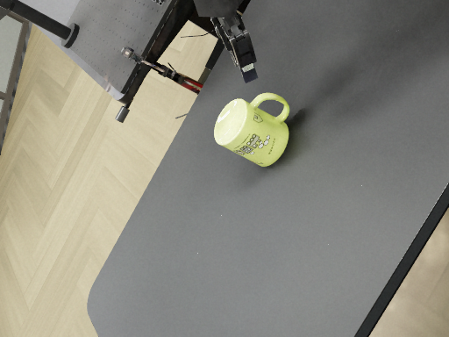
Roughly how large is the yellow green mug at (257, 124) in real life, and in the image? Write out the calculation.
Actual span ≈ 12.2 cm
Opposite edges: (224, 107), (288, 140)
Span in pixels = sqrt((288 - 224)^2 + (140 - 107)^2) = 72 px
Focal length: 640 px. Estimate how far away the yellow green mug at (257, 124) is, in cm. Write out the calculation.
Depth = focal length * actual span / span in pixels = 640 * 12.2 / 72 = 108.4 cm
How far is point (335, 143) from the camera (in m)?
0.99
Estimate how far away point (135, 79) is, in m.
1.37
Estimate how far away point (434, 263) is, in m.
1.67
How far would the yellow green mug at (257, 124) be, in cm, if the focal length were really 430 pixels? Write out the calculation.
Depth = focal length * actual span / span in pixels = 430 * 12.2 / 72 = 72.9 cm
